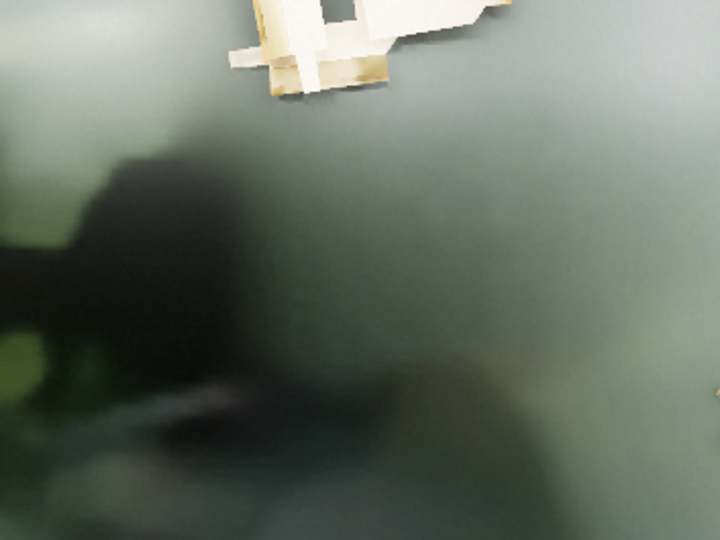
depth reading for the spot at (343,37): 13 cm.
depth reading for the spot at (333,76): 13 cm.
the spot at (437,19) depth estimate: 13 cm.
